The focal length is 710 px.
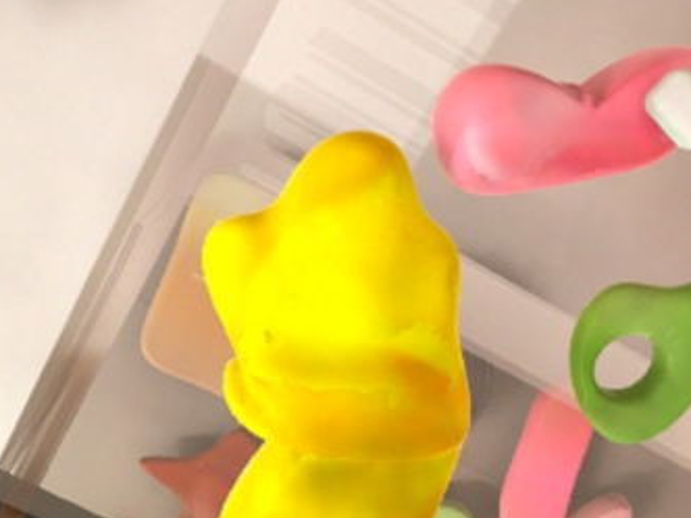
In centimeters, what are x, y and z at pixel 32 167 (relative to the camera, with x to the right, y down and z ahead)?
(-10.7, -3.1, 23.6)

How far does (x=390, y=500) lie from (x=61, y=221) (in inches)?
6.77

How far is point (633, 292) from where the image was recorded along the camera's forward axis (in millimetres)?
122

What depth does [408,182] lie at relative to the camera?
0.112 m

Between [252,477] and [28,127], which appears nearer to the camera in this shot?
[252,477]

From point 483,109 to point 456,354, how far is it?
3.9 cm

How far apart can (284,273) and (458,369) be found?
32 millimetres

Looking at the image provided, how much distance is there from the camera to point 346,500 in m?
0.116

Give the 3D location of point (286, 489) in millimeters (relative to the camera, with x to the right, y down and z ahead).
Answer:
(-10, 38, 115)

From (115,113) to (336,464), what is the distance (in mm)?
163

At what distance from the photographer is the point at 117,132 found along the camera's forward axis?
0.771 feet

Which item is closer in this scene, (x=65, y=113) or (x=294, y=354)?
(x=294, y=354)

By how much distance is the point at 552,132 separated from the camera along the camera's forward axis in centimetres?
10.5

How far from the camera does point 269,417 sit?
107 mm

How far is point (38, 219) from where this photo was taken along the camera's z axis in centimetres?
24.0

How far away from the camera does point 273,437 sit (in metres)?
0.107

